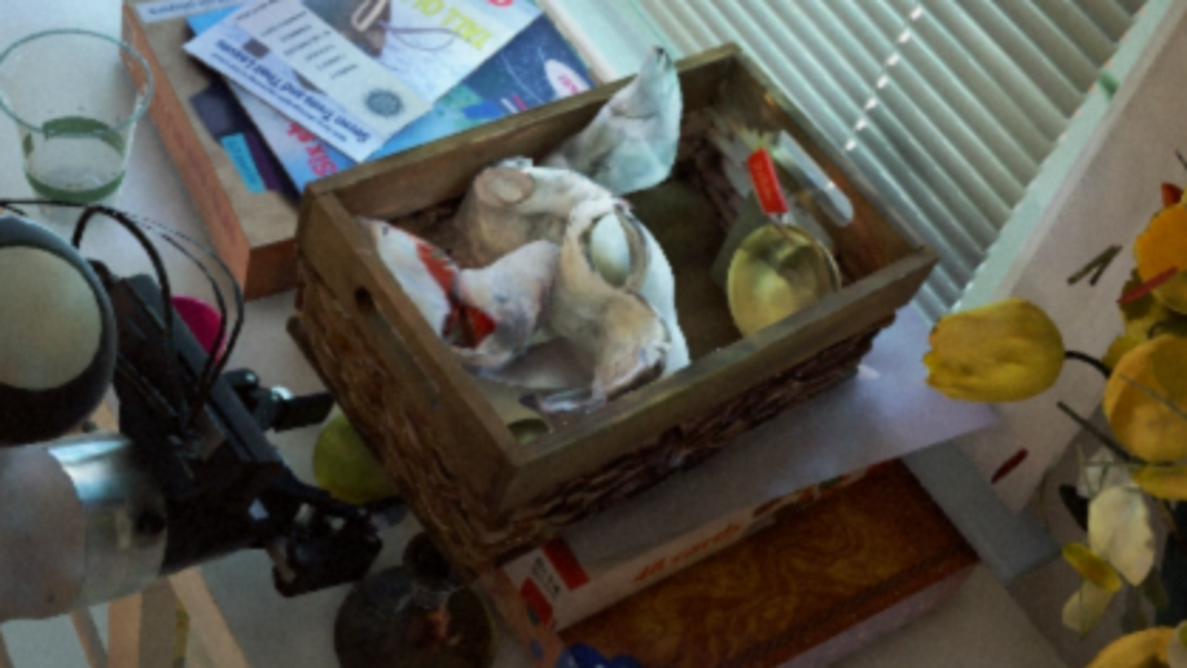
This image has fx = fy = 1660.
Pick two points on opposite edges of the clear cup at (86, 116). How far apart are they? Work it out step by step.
Real size ≈ 7.9 cm
Opposite edges: (0, 108), (135, 122)
Size in pixels = sqrt((135 - 0)^2 + (122 - 108)^2) = 136 px
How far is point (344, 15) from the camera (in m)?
1.194
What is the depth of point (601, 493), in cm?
88.9
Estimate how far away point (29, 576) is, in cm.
77.2
